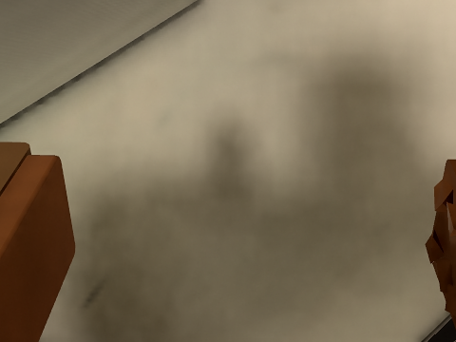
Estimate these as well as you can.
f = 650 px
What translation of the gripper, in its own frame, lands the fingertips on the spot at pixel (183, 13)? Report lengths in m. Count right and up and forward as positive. (-0.020, -0.014, 0.115)
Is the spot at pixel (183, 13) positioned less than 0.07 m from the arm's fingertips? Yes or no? No
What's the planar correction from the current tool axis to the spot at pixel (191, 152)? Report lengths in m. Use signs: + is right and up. (-0.018, -0.048)
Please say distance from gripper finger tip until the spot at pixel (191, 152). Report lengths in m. 0.111
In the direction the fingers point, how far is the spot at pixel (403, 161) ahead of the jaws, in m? 0.094
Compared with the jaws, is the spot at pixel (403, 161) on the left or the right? right
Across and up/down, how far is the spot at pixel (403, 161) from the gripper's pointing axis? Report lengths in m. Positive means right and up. (0.039, -0.048)
